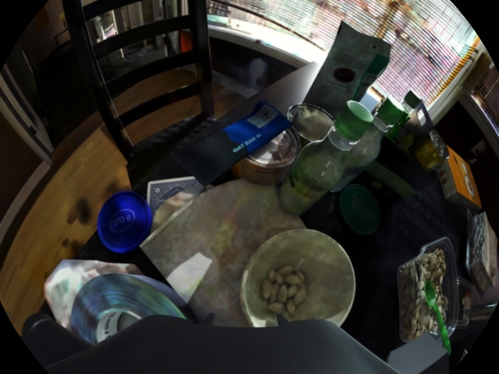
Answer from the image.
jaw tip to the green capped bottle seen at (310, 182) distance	13.0 centimeters
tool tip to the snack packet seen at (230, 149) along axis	8.7 centimeters
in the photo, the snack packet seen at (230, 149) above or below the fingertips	above
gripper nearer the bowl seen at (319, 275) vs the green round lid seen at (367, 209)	the bowl
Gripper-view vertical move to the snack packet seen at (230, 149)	up
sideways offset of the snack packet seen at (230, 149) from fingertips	1.7 centimeters left
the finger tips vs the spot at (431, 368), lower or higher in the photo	higher
